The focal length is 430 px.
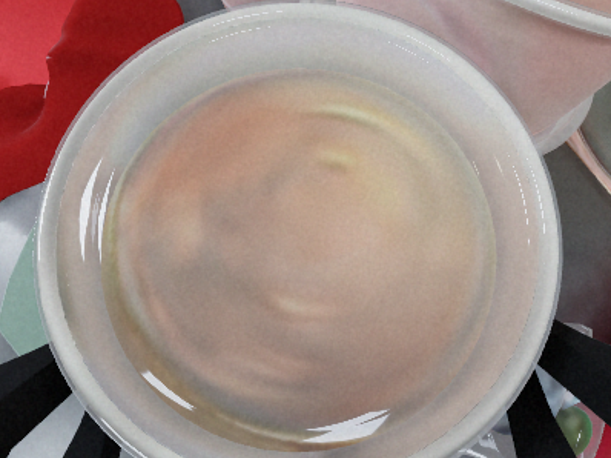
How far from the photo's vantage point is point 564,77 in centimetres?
9.6

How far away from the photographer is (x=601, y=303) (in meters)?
0.21

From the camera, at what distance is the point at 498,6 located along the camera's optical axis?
78 millimetres

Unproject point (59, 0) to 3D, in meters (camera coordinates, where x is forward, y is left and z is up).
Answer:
(0.280, 0.208, 0.185)

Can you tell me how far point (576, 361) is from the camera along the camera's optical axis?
0.07m

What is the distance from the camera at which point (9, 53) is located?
0.27 m

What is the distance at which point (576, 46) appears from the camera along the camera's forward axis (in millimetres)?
81

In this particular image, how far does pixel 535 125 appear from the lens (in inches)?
5.25

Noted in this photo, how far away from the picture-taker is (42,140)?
7.71 inches

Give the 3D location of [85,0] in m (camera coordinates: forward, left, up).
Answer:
(0.188, 0.121, 0.121)

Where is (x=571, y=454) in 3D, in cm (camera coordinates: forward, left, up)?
(8.1, -6.4, -5.7)

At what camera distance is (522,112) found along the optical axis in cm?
12.1
